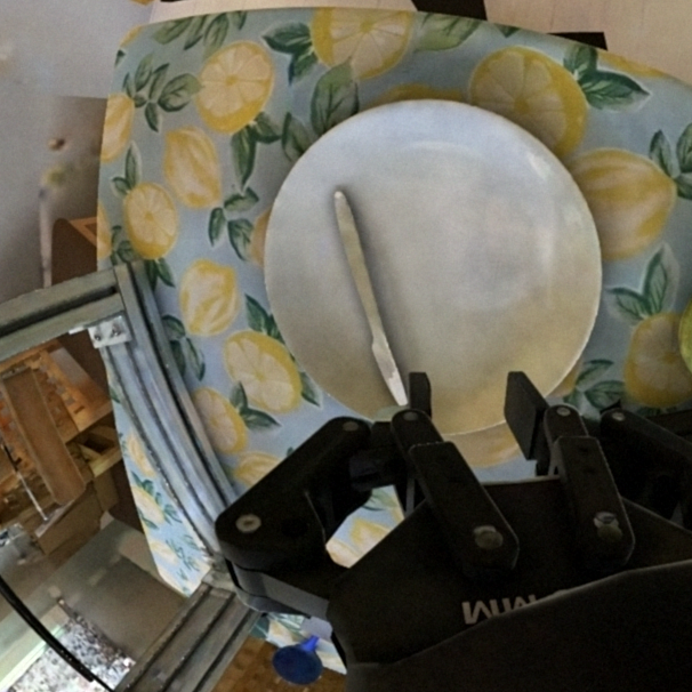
**What's the depth of the spot at pixel (175, 555) in this frame, in centimetres? Just the number.**
59.7

**distance camera the knife seen at (378, 343)
Report lengths in centimetres. Just the number.**
26.7

**Between the spot at pixel (139, 346) and the knife seen at (378, 343), how far is it, in centimetres? Just the number.**
23.1

**I'm trying to tell which is farther from the camera, the spot at pixel (307, 455) or the spot at pixel (139, 346).**
spot at pixel (139, 346)

